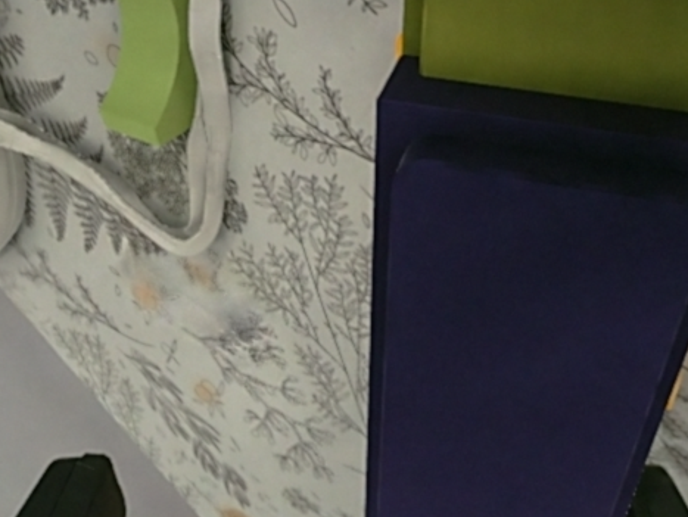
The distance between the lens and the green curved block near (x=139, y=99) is 11 in.
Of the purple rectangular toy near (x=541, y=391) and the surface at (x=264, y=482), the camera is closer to the purple rectangular toy near (x=541, y=391).
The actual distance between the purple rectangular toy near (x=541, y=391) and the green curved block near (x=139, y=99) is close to 9 in.
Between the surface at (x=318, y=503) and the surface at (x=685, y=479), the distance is 8 in.
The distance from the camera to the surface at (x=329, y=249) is 12 in.
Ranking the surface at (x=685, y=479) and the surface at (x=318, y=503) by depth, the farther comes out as the surface at (x=318, y=503).
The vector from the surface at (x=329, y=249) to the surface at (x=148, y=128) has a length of 3 in.
